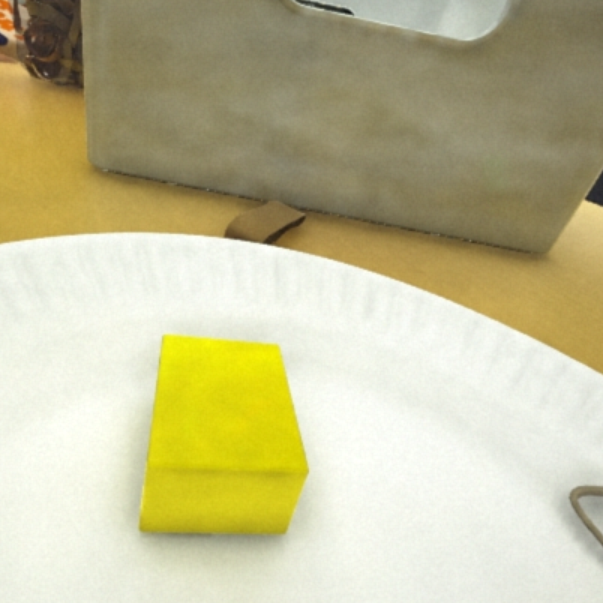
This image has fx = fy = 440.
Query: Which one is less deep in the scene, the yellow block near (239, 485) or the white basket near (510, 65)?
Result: The yellow block
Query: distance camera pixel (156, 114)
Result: 0.199 meters
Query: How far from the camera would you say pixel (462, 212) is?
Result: 0.240 meters
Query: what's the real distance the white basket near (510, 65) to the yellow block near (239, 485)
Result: 0.210 meters
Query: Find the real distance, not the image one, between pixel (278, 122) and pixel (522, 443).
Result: 0.161 meters
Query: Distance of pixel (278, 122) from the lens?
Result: 0.206 meters
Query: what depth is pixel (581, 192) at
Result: 0.239 meters
